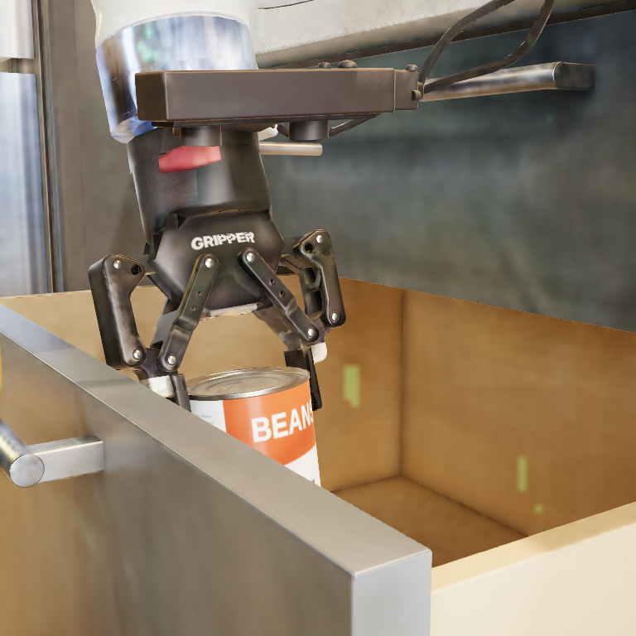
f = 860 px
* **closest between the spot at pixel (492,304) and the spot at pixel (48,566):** the spot at pixel (48,566)
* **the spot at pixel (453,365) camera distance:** 933 mm
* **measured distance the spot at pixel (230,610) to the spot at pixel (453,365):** 711 mm
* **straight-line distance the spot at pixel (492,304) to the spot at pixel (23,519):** 295 mm
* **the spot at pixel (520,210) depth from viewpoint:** 500 mm
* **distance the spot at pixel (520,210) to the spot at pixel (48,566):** 319 mm
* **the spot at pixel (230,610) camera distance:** 244 mm
